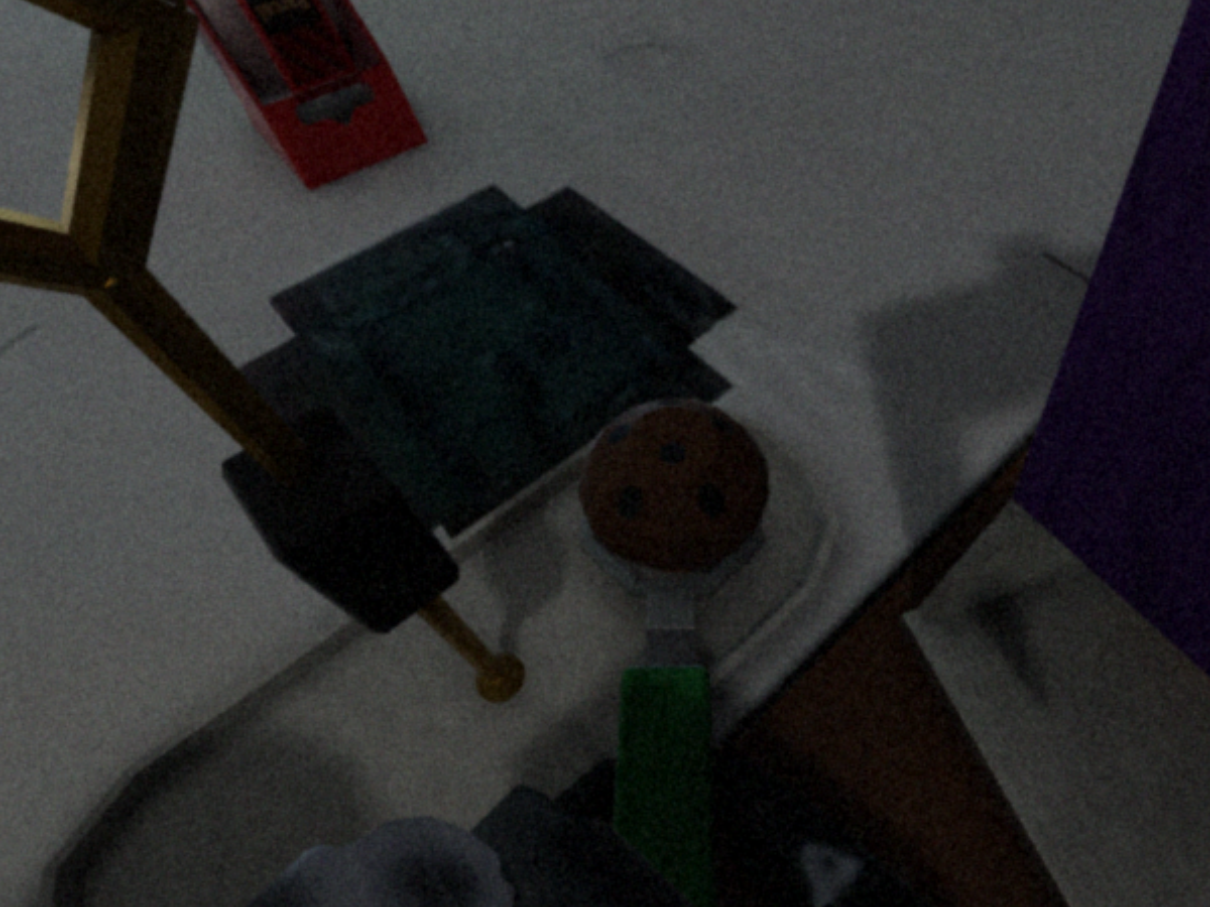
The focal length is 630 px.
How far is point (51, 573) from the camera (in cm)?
18.2
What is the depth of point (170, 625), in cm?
17.4
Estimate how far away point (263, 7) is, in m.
0.246
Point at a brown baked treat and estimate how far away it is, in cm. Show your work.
Location: (654, 506)
Edge pixels: (611, 549), (737, 422)
Size in the image = √((737 - 611)² + (549 - 422)²) = 179 px
Actual size ≈ 4.4 cm
Distance from the camera = focal length · actual size / size in the image = 630 · 4.4 / 179 = 15.5 cm
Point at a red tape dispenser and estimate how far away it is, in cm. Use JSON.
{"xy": [285, 45], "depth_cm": 25.1}
